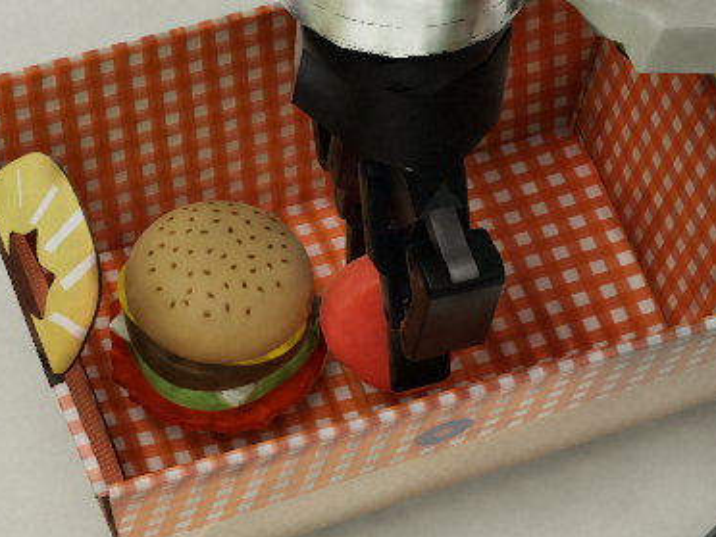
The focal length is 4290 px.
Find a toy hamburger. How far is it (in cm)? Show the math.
Location: (193, 318)
Opposite edges: (218, 200), (218, 433)
Apparent size = 433 - 200 = 233 px
Real size ~ 8.1 cm
Depth = focal length * real size / apparent size = 4290 * 8.1 / 233 = 149.1 cm
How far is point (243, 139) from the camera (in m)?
1.55
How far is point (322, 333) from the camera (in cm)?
152.6
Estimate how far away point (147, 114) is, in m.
1.52
